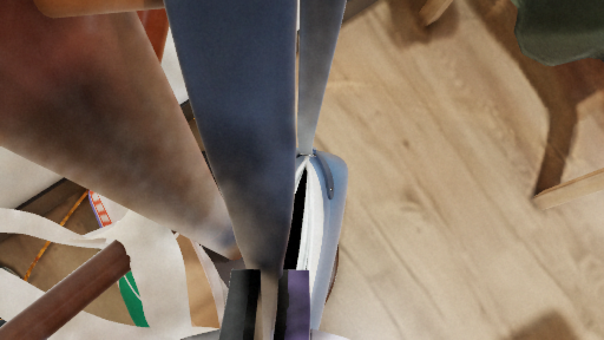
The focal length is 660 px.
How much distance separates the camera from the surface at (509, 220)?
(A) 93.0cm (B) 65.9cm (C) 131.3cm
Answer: C
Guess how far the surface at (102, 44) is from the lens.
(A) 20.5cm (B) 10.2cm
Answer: B
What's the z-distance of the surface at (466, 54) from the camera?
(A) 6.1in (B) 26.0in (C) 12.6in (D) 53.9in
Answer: D
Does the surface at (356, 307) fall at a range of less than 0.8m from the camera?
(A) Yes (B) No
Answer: B
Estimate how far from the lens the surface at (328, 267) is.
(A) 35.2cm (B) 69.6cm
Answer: B
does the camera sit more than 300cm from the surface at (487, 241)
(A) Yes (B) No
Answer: B
